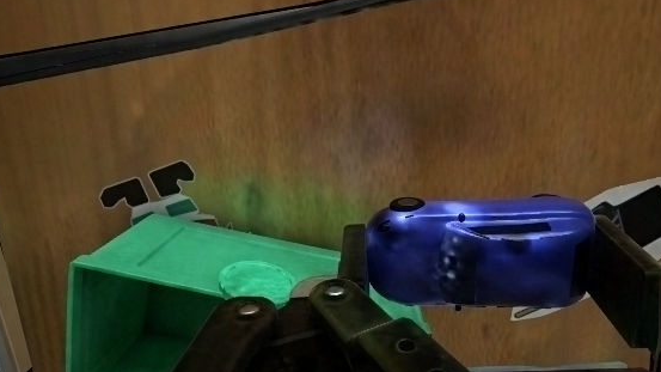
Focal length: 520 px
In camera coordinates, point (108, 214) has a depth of 265 mm.
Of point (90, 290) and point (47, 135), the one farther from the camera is point (47, 135).
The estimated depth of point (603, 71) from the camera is 217 mm.
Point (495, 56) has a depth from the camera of 220 mm.
